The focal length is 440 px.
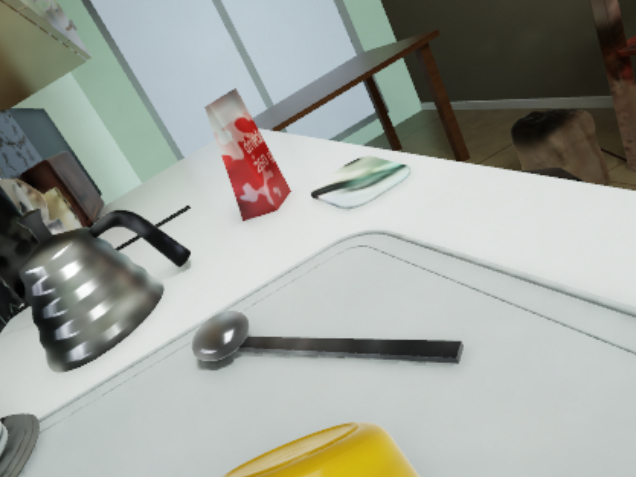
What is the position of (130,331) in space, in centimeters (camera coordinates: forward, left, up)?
(42.2, 19.6, -9.7)

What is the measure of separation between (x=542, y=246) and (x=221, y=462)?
22.0 centimetres

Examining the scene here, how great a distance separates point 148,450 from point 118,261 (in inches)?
9.83

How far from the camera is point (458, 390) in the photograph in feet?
0.711

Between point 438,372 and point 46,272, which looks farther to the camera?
point 46,272

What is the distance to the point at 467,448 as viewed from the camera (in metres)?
0.191

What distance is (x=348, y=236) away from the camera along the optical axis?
1.290 feet

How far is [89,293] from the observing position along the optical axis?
410 mm

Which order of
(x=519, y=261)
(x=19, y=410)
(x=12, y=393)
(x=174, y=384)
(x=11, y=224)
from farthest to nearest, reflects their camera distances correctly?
1. (x=11, y=224)
2. (x=12, y=393)
3. (x=19, y=410)
4. (x=174, y=384)
5. (x=519, y=261)

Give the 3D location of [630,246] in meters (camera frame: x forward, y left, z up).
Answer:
(0.262, -0.152, -0.004)

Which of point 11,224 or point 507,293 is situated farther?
point 11,224

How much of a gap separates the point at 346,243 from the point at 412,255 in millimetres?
72

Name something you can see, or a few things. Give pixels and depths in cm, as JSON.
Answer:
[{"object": "spoon", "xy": [206, 340], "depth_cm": 30.1}, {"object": "yellow bowl", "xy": [360, 473], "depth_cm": 13.5}, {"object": "steel gooseneck kettle", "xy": [102, 302], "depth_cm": 41.6}, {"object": "red box", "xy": [244, 140], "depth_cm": 52.2}]

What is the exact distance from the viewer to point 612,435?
178 millimetres

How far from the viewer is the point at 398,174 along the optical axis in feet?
1.530

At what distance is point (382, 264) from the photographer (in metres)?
0.336

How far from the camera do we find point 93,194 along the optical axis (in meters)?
1.343

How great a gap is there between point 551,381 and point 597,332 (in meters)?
0.032
